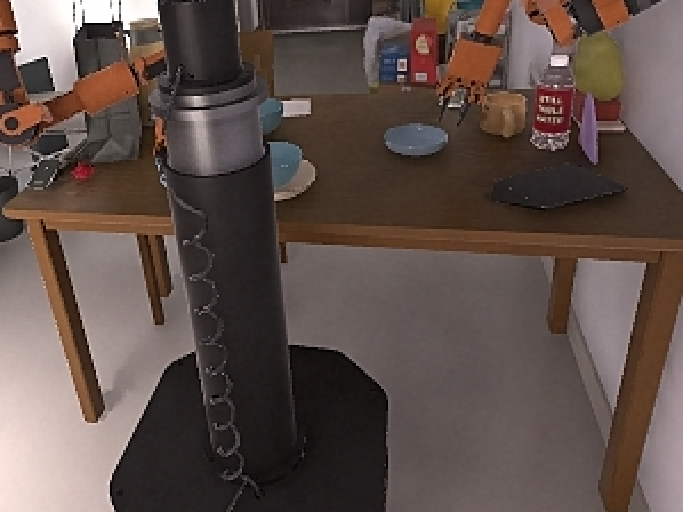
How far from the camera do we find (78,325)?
149.4 centimetres

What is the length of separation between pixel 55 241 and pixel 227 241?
30.18 inches

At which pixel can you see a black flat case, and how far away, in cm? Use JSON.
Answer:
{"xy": [521, 188], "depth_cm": 118.7}

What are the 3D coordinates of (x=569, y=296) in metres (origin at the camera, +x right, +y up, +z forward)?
(0.638, -0.100, 1.914)

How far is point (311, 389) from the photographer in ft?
4.08

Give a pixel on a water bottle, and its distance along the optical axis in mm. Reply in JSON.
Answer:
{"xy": [556, 131], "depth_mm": 1331}

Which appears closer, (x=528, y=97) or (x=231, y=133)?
(x=231, y=133)

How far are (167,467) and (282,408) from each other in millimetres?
253

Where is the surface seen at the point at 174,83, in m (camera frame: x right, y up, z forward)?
(-0.211, 0.220, 0.707)

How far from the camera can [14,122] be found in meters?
0.71

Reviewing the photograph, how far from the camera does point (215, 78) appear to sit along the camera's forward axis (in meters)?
0.70

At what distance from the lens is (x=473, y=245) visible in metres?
1.20

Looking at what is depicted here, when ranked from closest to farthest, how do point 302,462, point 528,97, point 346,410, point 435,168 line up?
point 302,462
point 346,410
point 435,168
point 528,97

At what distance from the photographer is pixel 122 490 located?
3.403 ft

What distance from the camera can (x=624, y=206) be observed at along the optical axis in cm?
115.4

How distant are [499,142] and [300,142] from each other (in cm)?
44.9

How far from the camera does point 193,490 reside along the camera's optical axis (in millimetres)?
1047

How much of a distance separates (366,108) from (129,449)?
3.416ft

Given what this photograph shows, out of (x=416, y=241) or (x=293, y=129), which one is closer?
(x=416, y=241)
